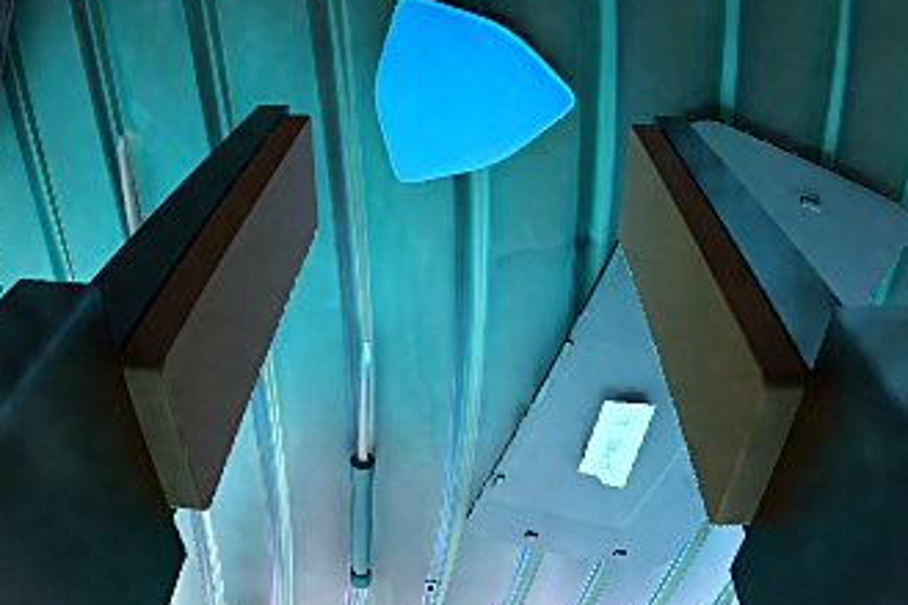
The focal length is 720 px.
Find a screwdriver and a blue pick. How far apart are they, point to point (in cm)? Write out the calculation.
Screwdriver: at (360, 529), depth ~ 15.6 cm
Blue pick: at (440, 100), depth ~ 11.3 cm
Gap in the image plane ~ 9.3 cm
Depth gap = 15.6 - 11.3 = 4.3 cm
Distance = sqrt(gap in the image plane**2 + depth gap**2) = sqrt(9.3**2 + 4.3**2) = 10.2 cm
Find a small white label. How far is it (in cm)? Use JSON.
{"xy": [611, 435], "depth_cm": 14.3}
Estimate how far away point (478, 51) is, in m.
0.109
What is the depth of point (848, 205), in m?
0.120
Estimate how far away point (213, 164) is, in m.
0.066
